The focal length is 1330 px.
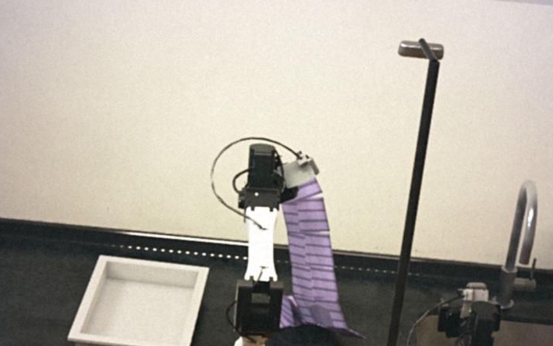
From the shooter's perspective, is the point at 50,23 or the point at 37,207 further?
the point at 37,207

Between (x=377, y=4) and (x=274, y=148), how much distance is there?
59.3 centimetres

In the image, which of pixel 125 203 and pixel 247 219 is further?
pixel 125 203

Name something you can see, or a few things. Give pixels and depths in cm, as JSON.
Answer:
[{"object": "tub", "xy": [139, 302], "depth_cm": 332.7}, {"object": "purple striped cloth", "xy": [306, 246], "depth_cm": 310.8}]

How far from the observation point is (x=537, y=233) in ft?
11.487

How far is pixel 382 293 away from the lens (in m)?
3.463

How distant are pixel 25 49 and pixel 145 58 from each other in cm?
30.2

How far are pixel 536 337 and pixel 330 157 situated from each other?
70.9cm

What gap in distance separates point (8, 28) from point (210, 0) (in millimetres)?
510

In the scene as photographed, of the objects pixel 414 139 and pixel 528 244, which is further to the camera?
pixel 414 139

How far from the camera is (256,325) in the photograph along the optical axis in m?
2.656

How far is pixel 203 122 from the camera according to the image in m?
3.398

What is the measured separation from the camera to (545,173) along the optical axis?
3.417m

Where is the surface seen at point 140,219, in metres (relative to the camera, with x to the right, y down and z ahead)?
(-0.363, 0.123, 3.541)

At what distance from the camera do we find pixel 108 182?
349.4 centimetres

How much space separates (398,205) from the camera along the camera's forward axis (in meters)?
3.482

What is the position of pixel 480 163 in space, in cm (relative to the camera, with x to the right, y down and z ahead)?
(52.2, -2.4, 341.4)

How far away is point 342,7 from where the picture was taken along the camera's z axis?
127.30 inches
